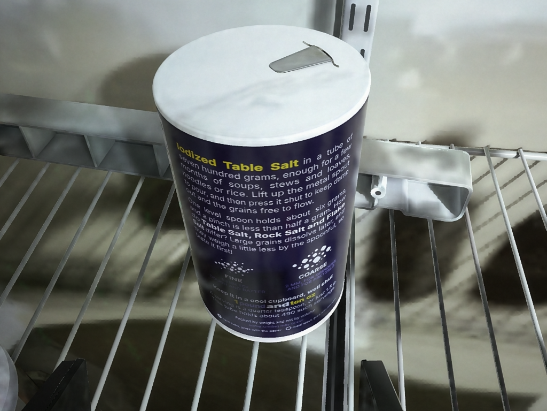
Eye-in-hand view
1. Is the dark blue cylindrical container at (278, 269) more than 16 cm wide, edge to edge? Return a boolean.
false
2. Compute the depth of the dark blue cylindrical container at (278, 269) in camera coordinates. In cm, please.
21.1
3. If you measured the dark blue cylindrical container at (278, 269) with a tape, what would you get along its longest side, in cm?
15.3
